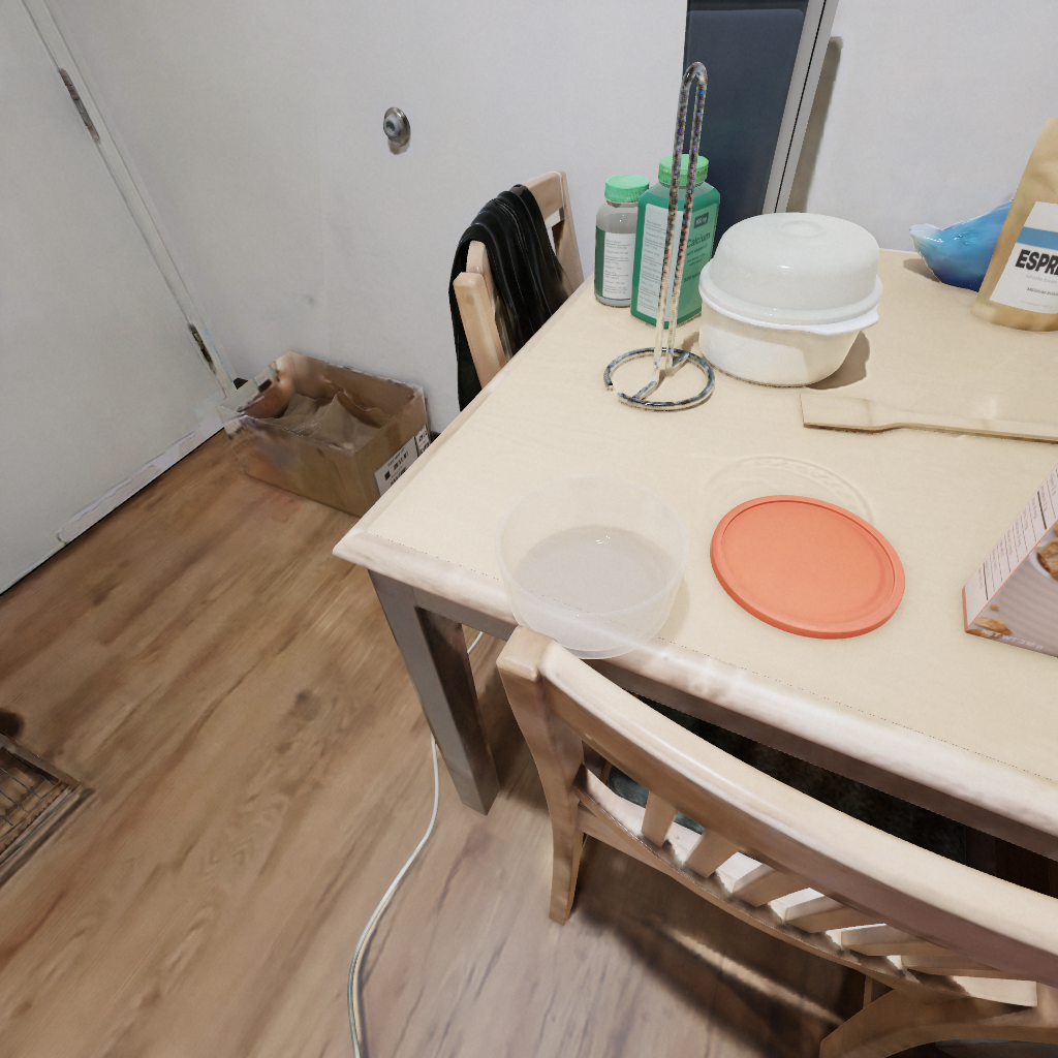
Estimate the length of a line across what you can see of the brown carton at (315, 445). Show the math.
Actual size ≈ 41.3 cm
Opposite edges: (297, 494), (345, 366)
Size in pixels = √((345 - 297)² + (494 - 366)²) = 137 px
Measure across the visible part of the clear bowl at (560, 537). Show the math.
Actual size ≈ 15.1 cm
Opposite edges: (505, 511), (671, 606)
Size in pixels = √((671 - 505)² + (606 - 511)²) = 191 px
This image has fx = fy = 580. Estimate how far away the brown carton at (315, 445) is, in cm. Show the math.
Depth = focal length · actual size / size in pixels = 580 · 41.3 / 137 = 174.8 cm
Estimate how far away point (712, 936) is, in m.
0.974
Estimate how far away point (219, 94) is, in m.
1.344
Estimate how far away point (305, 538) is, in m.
1.663
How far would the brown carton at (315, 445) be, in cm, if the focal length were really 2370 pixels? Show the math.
Depth = focal length · actual size / size in pixels = 2370 · 41.3 / 137 = 714.5 cm
